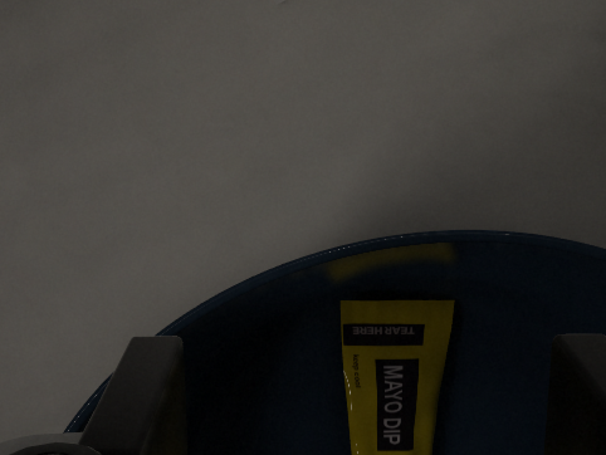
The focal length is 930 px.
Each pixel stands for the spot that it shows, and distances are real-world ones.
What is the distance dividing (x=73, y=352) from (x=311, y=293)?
0.070 meters

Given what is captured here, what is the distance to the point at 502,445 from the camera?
0.241 metres

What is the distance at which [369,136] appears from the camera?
0.228 meters

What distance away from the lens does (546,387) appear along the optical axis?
0.238 meters

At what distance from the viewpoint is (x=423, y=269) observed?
0.683 feet

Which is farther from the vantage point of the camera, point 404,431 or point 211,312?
point 404,431

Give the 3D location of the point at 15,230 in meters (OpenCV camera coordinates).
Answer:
(-0.072, 0.001, 0.233)

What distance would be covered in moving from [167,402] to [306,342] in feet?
0.391

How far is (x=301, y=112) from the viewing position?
22.6 centimetres

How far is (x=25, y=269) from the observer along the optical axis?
235 millimetres

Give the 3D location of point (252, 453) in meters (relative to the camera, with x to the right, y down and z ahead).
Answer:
(-0.013, 0.059, 0.241)

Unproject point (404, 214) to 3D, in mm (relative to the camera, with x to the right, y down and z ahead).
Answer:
(25, -3, 232)

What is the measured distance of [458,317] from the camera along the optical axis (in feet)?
0.764

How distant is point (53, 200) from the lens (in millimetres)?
231

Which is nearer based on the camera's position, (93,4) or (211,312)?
(211,312)

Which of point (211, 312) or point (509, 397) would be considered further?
point (509, 397)

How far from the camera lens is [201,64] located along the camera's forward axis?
0.223 metres

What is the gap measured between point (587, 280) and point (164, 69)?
0.109 meters

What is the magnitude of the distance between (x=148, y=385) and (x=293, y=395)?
0.421 feet

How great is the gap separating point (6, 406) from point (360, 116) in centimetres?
11.9

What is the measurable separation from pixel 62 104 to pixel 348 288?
0.082 metres
